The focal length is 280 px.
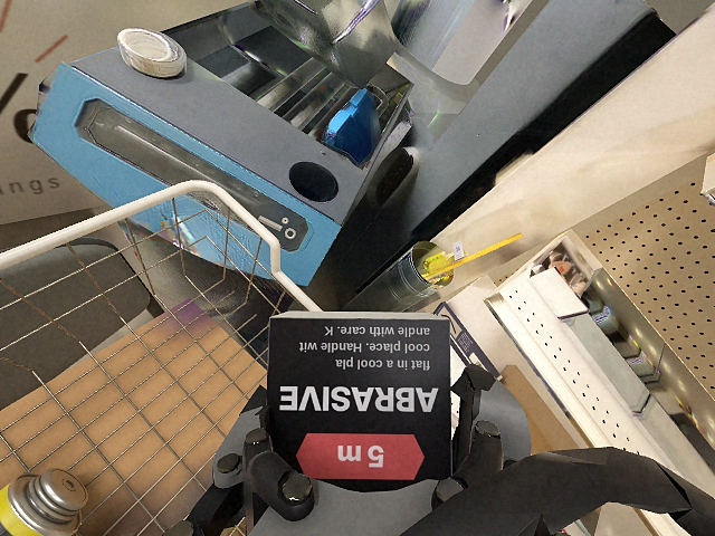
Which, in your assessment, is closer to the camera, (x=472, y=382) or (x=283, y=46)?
(x=472, y=382)

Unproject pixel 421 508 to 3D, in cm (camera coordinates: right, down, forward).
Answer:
(1.8, 6.7, 7.7)

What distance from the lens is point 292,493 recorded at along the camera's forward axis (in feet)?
0.244

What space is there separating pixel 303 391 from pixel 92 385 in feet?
1.064

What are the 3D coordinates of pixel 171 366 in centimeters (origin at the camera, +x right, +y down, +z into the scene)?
(-22.7, 12.1, 33.8)

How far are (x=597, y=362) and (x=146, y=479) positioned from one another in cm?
72.0

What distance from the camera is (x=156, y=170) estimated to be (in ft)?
1.375

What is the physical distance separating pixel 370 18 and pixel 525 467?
2.679ft

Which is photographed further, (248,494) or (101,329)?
(101,329)

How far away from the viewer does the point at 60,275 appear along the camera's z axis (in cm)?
34.7

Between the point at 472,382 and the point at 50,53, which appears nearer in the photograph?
the point at 472,382

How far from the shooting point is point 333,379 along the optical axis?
133mm

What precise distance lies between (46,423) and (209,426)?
150 millimetres

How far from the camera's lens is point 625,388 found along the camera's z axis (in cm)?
51.8

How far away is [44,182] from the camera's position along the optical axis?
0.902 metres

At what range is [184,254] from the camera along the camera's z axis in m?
0.674

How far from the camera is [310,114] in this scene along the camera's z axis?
0.631 metres
